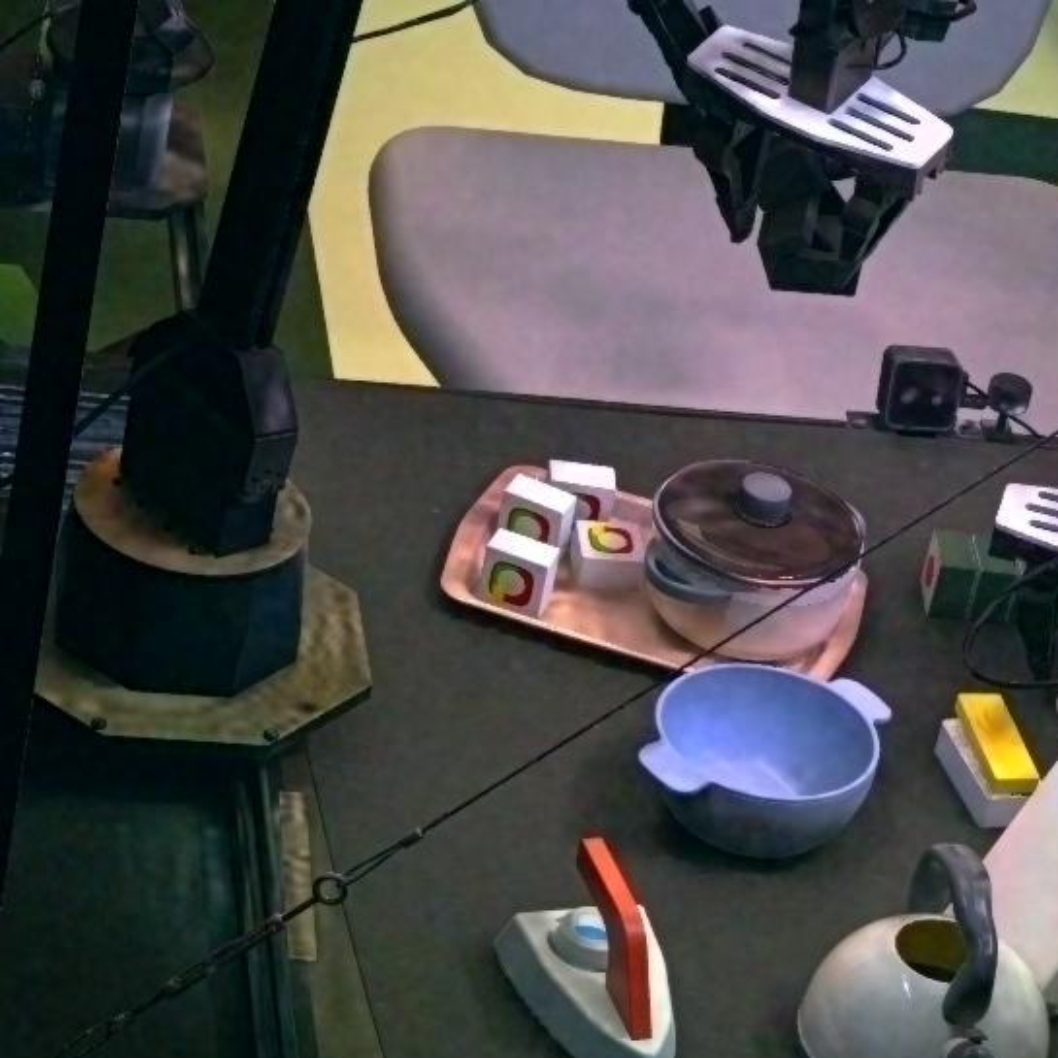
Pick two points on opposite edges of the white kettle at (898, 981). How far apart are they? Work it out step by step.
Real size ≈ 11.2 cm
Edge pixels: (810, 981), (1036, 981)
Size in the image = 1036 − 810 = 226 px
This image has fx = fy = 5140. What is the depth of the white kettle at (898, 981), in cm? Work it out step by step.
Distance = focal length × real size ÷ size in the image = 5140 × 11.2 ÷ 226 = 254.7 cm
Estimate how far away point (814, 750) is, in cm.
275.1
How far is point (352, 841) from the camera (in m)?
2.638
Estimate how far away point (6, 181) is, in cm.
305.9
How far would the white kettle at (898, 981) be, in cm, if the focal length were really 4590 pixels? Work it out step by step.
Distance = focal length × real size ÷ size in the image = 4590 × 11.2 ÷ 226 = 227.5 cm
